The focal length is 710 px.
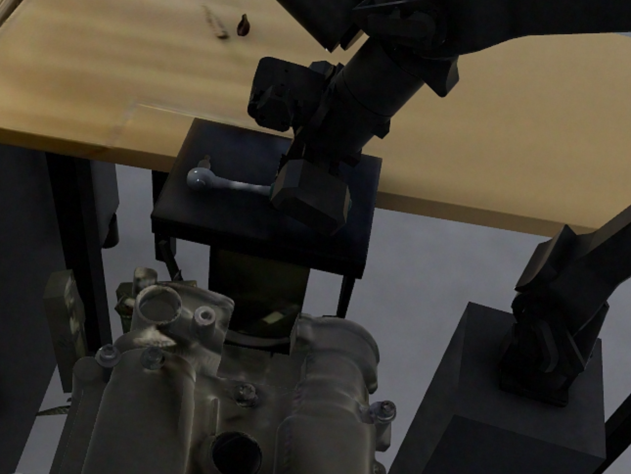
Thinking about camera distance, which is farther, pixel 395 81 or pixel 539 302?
pixel 539 302

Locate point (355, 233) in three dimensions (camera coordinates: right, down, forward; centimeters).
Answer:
(3.9, -0.3, 68.6)

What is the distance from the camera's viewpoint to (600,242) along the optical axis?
547mm

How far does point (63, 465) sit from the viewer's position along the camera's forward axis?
365mm

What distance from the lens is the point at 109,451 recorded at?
34.7 cm

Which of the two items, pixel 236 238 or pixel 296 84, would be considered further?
pixel 236 238

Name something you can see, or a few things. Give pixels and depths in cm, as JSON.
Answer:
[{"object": "ratchet wrench", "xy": [202, 178], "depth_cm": 67.9}, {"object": "flanged bolt", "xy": [103, 357], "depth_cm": 37.8}]

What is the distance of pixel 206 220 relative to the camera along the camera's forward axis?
670mm

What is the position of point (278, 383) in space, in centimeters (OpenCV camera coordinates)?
(-2.3, 9.0, 43.4)

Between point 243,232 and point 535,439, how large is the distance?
328 millimetres

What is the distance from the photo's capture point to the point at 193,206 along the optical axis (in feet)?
2.235

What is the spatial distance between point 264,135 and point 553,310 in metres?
0.357

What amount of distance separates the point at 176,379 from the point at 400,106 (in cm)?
30.0

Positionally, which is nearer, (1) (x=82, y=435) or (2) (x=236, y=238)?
(1) (x=82, y=435)

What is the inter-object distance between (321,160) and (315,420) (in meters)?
0.263

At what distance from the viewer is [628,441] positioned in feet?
4.071

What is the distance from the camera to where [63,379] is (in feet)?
1.834

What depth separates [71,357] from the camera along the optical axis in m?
0.533
